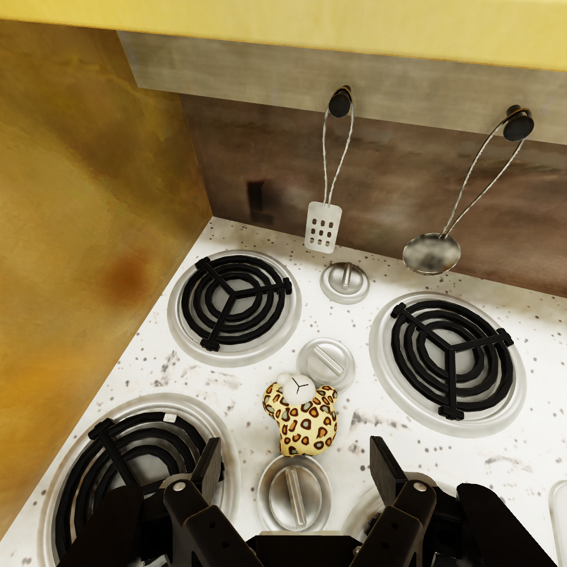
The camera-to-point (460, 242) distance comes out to 0.283 m.
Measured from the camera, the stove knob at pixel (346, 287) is 0.285 m away.
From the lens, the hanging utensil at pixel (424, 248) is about 0.234 m away.
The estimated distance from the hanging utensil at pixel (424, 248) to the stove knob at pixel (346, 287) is 0.079 m.
